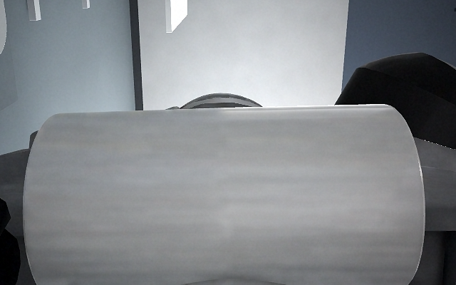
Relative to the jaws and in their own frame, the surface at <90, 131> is 1.0 inches left, 0.6 inches up and 0.3 inches forward.
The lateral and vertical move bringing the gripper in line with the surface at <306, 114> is 0.4 inches right and 0.6 inches up.
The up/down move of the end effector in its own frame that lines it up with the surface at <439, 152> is 3.2 inches down.
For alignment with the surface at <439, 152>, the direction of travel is right.
